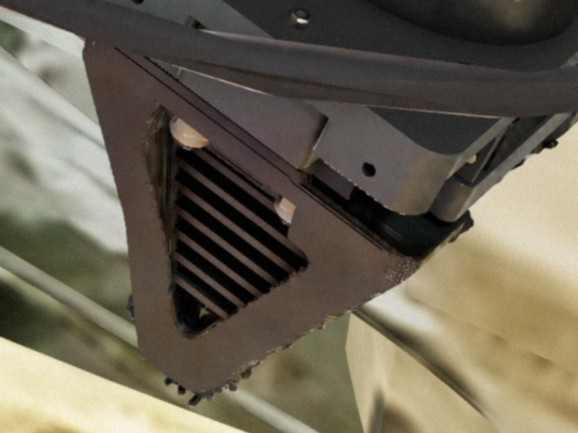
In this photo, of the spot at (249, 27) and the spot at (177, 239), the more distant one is the spot at (177, 239).
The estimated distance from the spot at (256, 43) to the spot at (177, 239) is 4.4 inches.
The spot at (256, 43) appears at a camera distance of 11.0 inches.
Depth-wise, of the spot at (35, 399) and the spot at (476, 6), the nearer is the spot at (476, 6).
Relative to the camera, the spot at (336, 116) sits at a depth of 12.7 inches.
